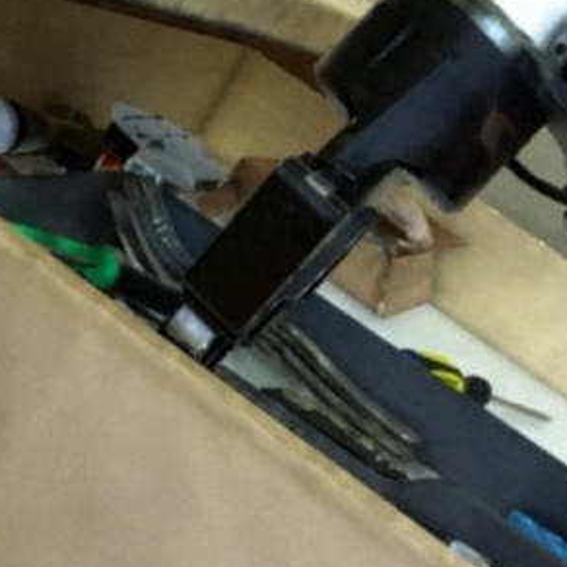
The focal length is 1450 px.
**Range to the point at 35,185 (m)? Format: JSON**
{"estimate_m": 0.727}

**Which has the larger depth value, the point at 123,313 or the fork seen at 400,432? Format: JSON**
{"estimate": "fork seen at 400,432"}

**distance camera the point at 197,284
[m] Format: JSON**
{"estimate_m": 0.488}

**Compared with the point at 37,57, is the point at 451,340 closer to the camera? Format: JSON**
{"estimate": false}

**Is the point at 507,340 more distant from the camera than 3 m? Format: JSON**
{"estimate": false}

